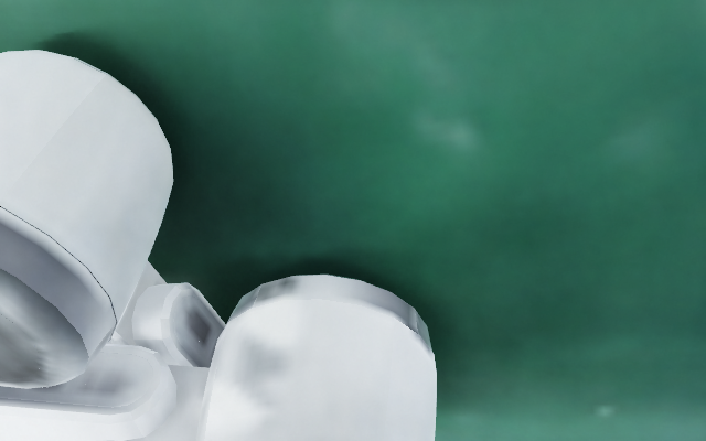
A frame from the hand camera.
the point at (353, 406) vs the point at (2, 300) farther: point at (353, 406)
spatial distance the point at (384, 387) to the point at (2, 300) (centimetres): 7.7
the point at (130, 144) z-depth (centimetres): 12.9
camera range to the point at (131, 211) (centimetres): 12.5
